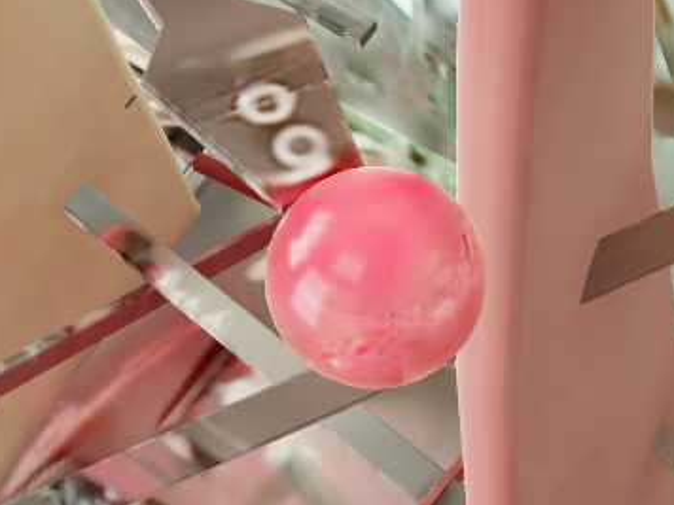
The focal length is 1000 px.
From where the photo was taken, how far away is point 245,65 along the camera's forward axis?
0.21 m

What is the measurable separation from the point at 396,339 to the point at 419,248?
0.02 m

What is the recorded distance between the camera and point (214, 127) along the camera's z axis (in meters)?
0.20

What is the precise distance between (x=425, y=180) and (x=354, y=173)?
13 mm

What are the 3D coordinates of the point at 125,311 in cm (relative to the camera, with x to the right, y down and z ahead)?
(-15.7, 4.4, 78.4)

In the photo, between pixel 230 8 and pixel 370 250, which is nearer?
pixel 370 250

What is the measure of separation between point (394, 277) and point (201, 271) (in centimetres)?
69.3

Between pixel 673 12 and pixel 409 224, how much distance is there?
599mm

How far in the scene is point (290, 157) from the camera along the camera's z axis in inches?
7.79

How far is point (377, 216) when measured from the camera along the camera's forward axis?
0.17m

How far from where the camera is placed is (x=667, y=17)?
703 mm

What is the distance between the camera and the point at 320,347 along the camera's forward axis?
178 mm

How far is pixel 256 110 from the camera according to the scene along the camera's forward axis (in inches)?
8.10

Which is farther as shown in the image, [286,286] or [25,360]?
[25,360]

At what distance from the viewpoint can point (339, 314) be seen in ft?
0.57

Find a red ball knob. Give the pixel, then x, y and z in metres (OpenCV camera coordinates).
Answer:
[366, 316], at (0.005, 0.011, 0.172)

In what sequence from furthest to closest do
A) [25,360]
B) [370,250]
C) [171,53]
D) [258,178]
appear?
[25,360]
[171,53]
[258,178]
[370,250]

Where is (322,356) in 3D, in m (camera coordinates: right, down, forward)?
(-0.002, 0.018, 0.179)
